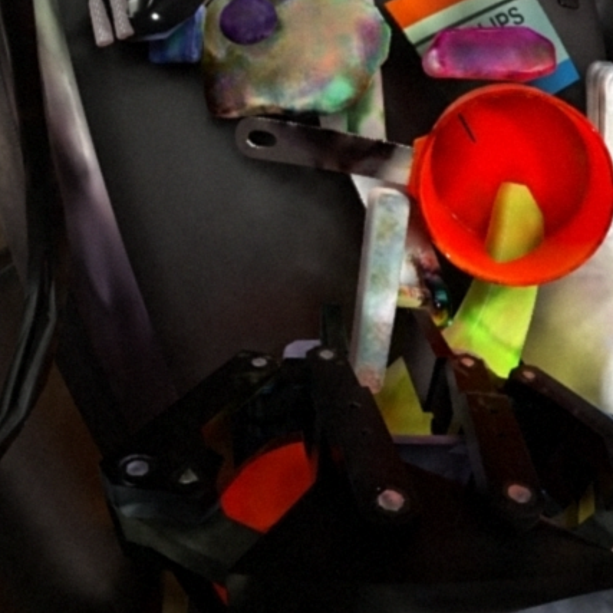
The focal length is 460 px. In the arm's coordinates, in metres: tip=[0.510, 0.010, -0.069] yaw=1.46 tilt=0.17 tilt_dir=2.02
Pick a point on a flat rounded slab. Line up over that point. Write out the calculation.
Flat rounded slab: pixel (342, 48)
Going straight down, the gripper lands at: (366, 321)
Gap right in the image: about -0.017 m
Gap up in the image: about 0.101 m
Image right, in the arm's axes = (cos(yaw), sin(yaw)) = (cos(1.46), sin(1.46)) = (0.111, 0.994)
Image up, in the arm's axes = (-sin(yaw), cos(yaw)) = (-0.994, 0.111)
Move = gap right * image right + gap up * image up = -0.017 * (0.111, 0.994) + 0.101 * (-0.994, 0.111) = (-0.102, -0.006) m
Goal = tip + move = (0.510, 0.010) + (-0.102, -0.006) = (0.408, 0.004) m
Distance to move = sqrt((-0.102)^2 + (-0.006)^2) = 0.102 m
Lined up before moving (within 0.02 m)? 0.102 >= 0.02, so no
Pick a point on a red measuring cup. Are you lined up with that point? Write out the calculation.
Red measuring cup: pixel (513, 134)
Going straight down, the gripper lands at: (366, 321)
Gap right in the image: about 0.055 m
Gap up in the image: about 0.080 m
Image right, in the arm's axes = (cos(yaw), sin(yaw)) = (cos(1.46), sin(1.46)) = (0.111, 0.994)
Image up, in the arm's axes = (-sin(yaw), cos(yaw)) = (-0.994, 0.111)
Move = gap right * image right + gap up * image up = 0.055 * (0.111, 0.994) + 0.080 * (-0.994, 0.111) = (-0.073, 0.064) m
Goal = tip + move = (0.510, 0.010) + (-0.073, 0.064) = (0.437, 0.074) m
Distance to move = sqrt((-0.073)^2 + 0.064^2) = 0.097 m
Lined up (within 0.02 m)? 0.097 >= 0.02, so no
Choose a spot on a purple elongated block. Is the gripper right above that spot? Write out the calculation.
Purple elongated block: pixel (441, 59)
Going straight down, the gripper lands at: (366, 321)
Gap right in the image: about 0.017 m
Gap up in the image: about 0.101 m
Image right, in the arm's axes = (cos(yaw), sin(yaw)) = (cos(1.46), sin(1.46)) = (0.111, 0.994)
Image up, in the arm's axes = (-sin(yaw), cos(yaw)) = (-0.994, 0.111)
Move = gap right * image right + gap up * image up = 0.017 * (0.111, 0.994) + 0.101 * (-0.994, 0.111) = (-0.099, 0.028) m
Goal = tip + move = (0.510, 0.010) + (-0.099, 0.028) = (0.411, 0.038) m
Distance to move = sqrt((-0.099)^2 + 0.028^2) = 0.103 m
Lined up (within 0.02 m)? 0.103 >= 0.02, so no
